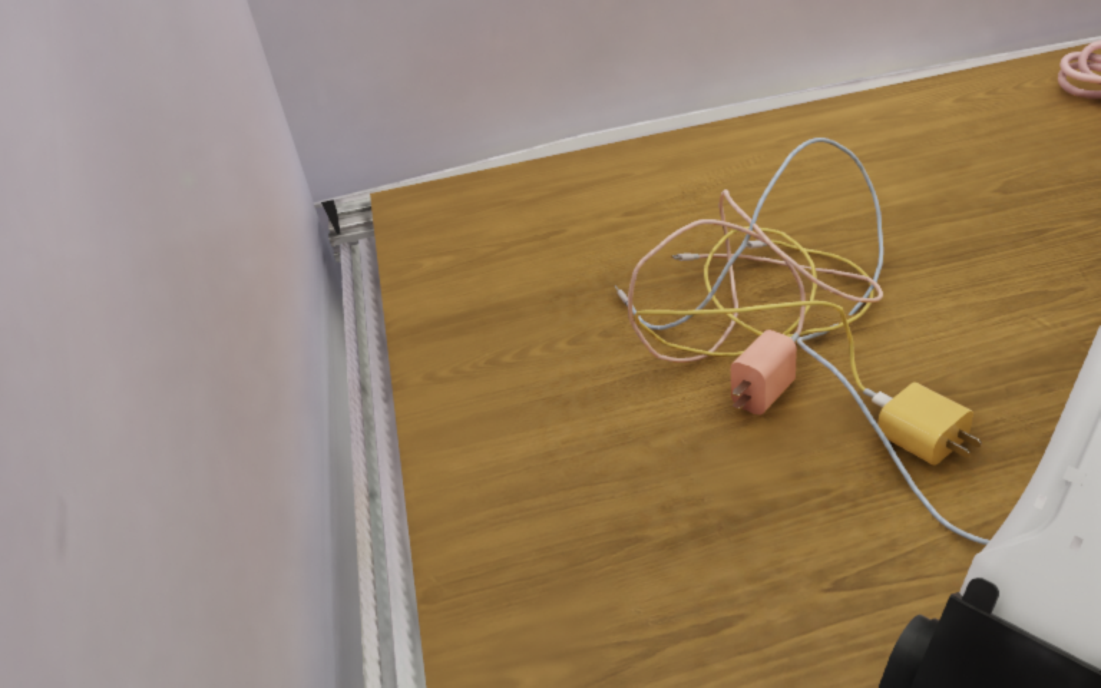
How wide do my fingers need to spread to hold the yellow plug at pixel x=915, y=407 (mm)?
56 millimetres

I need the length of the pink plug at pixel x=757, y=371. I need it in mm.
60 millimetres

